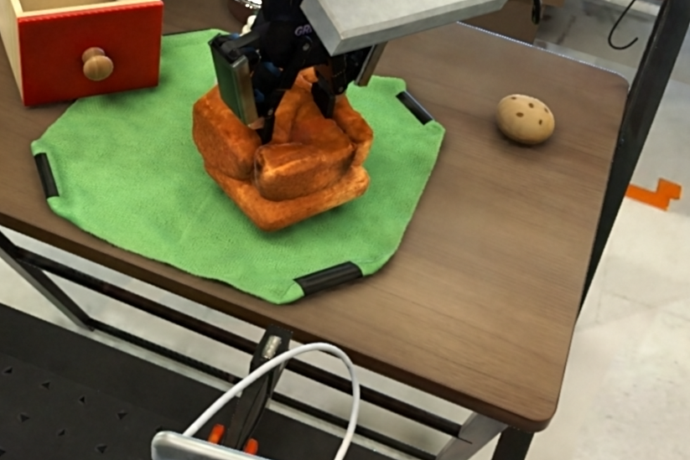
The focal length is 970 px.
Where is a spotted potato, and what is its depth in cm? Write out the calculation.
Pixel: (519, 114)
Endpoints: (496, 112), (554, 127)
Apparent size = √((554 − 496)² + (127 − 112)²) = 60 px
Physical size ≈ 5.2 cm
Depth = focal length × physical size ÷ apparent size = 970 × 5.2 ÷ 60 = 84.1 cm
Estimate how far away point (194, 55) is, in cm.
88.6
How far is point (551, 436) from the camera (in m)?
1.491
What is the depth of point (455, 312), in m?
0.706
